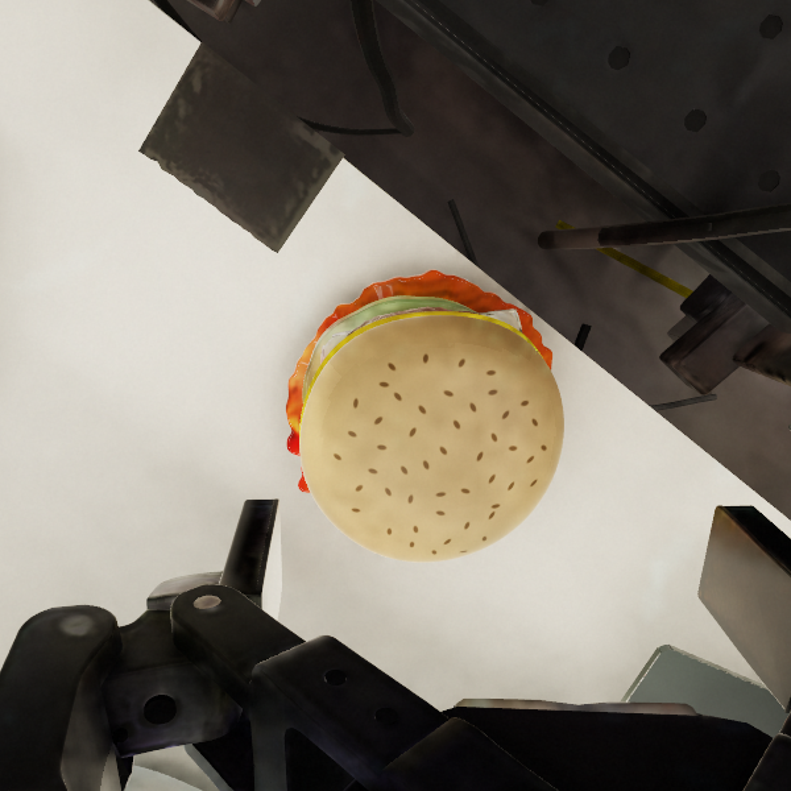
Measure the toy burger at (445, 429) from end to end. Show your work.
Real size ≈ 7.9 cm
Opposite edges: (305, 347), (546, 489)
Size in the image = √((546 − 305)² + (489 − 347)²) = 280 px
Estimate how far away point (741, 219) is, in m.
0.200
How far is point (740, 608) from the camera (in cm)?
14.4
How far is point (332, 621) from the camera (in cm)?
27.6
